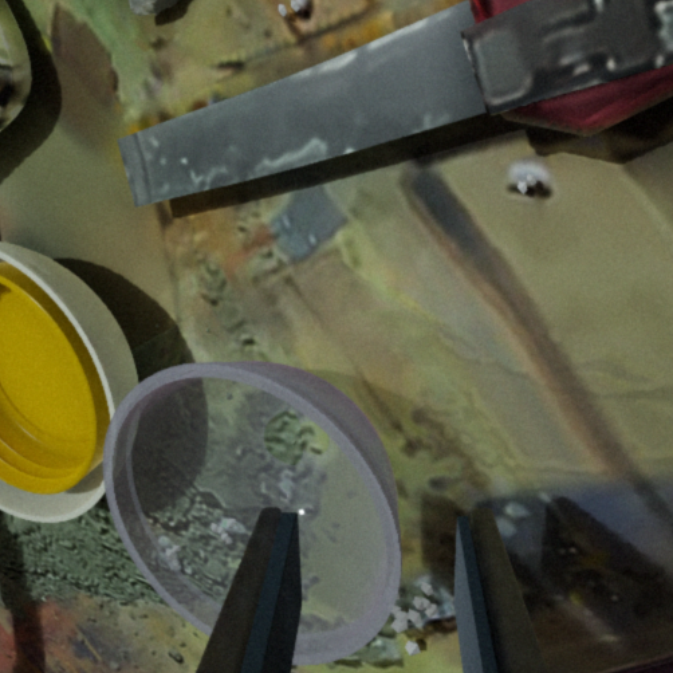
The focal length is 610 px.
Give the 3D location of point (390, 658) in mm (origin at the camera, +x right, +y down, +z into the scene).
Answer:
(17, 93, 186)

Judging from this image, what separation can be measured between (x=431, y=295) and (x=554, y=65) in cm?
5.9

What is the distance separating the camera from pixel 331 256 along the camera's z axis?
0.482 feet

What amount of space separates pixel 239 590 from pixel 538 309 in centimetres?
8.0

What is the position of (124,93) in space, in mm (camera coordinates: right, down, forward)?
(-54, -62, 155)

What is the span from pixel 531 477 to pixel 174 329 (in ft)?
0.337

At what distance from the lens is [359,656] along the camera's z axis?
0.623 ft

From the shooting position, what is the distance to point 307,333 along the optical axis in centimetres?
15.8

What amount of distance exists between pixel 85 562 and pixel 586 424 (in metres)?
0.179

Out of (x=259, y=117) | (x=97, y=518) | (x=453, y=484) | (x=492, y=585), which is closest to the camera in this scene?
(x=492, y=585)

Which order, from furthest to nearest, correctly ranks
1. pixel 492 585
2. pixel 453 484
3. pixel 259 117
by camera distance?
pixel 453 484 → pixel 259 117 → pixel 492 585

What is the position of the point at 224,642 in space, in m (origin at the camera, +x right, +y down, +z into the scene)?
(-0.015, 0.043, 0.092)

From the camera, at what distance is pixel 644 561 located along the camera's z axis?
14.1 cm

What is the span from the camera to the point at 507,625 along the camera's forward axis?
91 mm

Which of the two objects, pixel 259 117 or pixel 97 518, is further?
pixel 97 518

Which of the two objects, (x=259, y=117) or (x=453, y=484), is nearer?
(x=259, y=117)

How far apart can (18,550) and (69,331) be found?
0.125 meters

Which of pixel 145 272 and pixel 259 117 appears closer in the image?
pixel 259 117

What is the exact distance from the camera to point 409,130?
11.9 cm

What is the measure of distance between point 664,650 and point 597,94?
0.432 ft

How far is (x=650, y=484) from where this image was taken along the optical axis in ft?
0.439

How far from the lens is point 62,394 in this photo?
18.8 centimetres

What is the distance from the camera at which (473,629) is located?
3.74 inches
